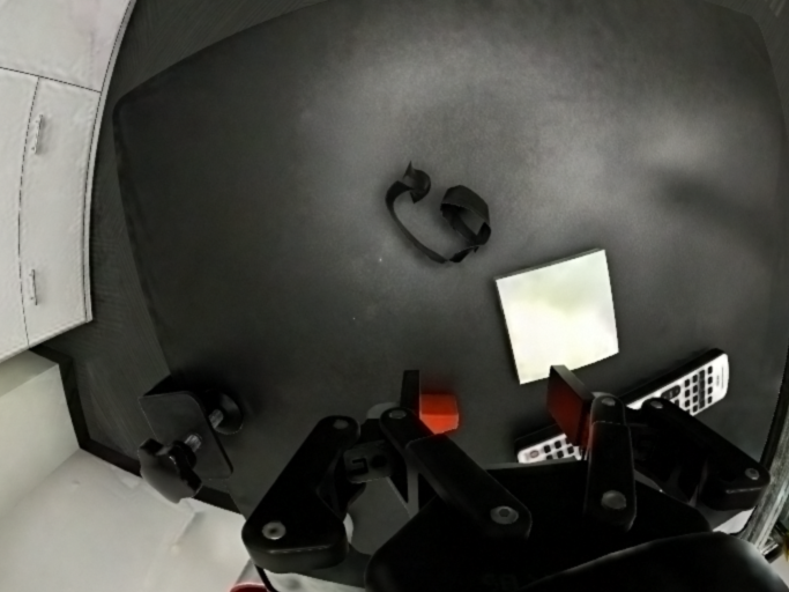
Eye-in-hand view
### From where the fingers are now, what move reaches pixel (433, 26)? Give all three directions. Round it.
Left by 2 cm / up by 21 cm / forward by 8 cm.

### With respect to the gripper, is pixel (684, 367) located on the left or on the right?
Right.

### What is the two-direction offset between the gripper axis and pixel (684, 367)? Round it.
Right by 19 cm / down by 3 cm.

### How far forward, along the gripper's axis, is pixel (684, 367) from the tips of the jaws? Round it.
7 cm.

